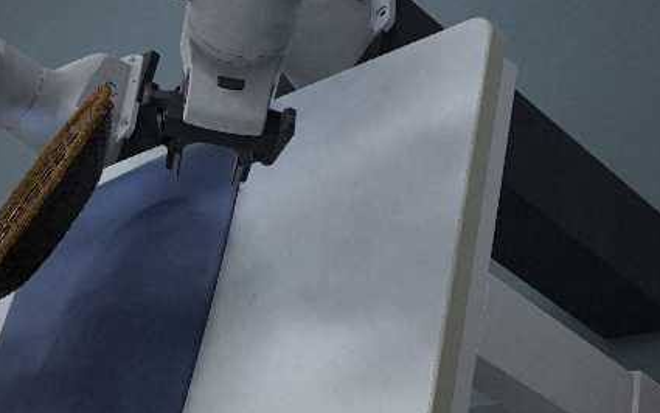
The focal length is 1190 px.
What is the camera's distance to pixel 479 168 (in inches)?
41.76

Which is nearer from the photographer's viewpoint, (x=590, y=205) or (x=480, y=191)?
(x=480, y=191)

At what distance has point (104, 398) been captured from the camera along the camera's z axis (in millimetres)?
1276

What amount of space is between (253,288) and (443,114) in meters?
0.259

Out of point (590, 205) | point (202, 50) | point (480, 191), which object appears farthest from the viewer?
point (590, 205)

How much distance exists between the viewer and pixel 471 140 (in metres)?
1.066

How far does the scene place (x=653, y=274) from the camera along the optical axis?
1710 millimetres

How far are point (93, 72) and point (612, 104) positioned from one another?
900mm

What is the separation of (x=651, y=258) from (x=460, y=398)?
31.71 inches

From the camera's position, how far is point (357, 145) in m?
1.182

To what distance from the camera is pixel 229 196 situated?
1293mm

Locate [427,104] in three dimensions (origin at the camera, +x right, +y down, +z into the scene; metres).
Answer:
(0.093, -0.096, 1.134)

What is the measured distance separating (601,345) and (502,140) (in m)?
0.820

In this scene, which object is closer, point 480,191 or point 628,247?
point 480,191

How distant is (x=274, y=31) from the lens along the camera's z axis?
91.1 cm

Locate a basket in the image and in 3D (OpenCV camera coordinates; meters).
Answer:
(17, 260), at (-0.290, 0.050, 1.097)

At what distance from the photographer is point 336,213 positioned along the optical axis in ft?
3.786

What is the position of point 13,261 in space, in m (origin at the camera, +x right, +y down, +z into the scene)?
(-0.294, 0.051, 1.094)
